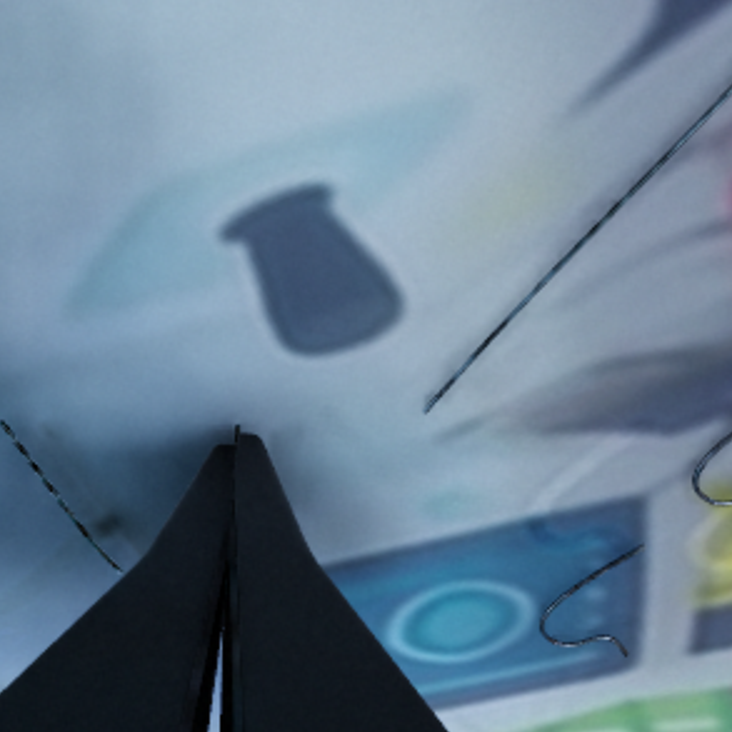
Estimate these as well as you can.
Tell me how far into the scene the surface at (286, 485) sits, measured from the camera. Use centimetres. 11.9 cm
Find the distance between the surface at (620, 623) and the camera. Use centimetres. 14.1 cm
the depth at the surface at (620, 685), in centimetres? 15.1 cm
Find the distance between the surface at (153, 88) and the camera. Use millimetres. 82 mm
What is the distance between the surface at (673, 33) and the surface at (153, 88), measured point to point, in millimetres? 56 mm
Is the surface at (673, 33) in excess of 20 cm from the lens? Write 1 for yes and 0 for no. 0
